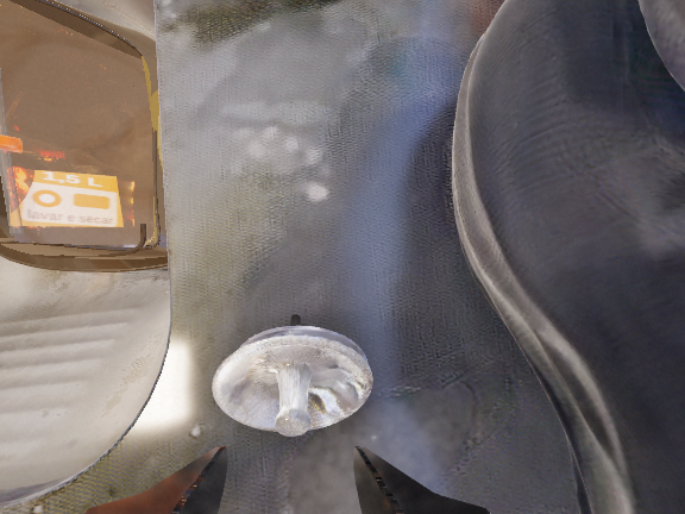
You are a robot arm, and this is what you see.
Not the length, the width: how wide is the sink strainer? Tell me briefly.
I'd say 5.7 cm.
Distance of the sink strainer from the lens? Tell me briefly.
The sink strainer sits about 13.0 cm away.
